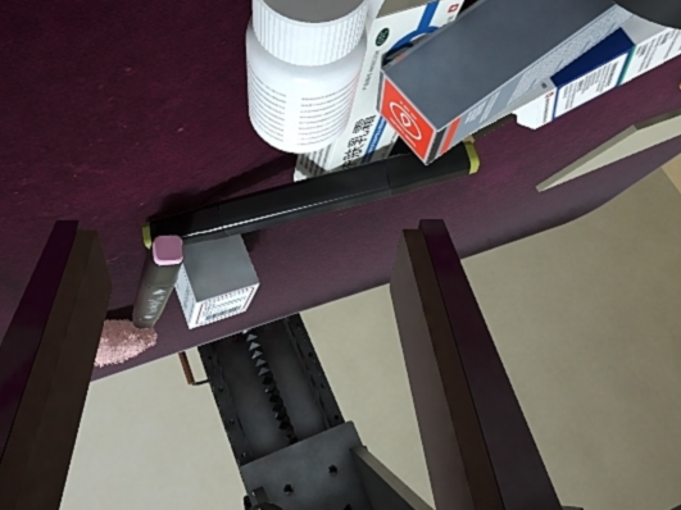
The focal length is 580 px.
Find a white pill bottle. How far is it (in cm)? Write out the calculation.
Position in the image: (305, 121)
Endpoints: (247, 81), (356, 90)
Size in the image = √((356 − 247)² + (90 − 81)²) = 109 px
Actual size ≈ 3.1 cm
Depth = focal length × actual size ÷ size in the image = 580 × 3.1 ÷ 109 = 16.5 cm
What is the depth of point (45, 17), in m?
0.14
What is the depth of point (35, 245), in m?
0.24
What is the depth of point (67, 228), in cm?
9.2
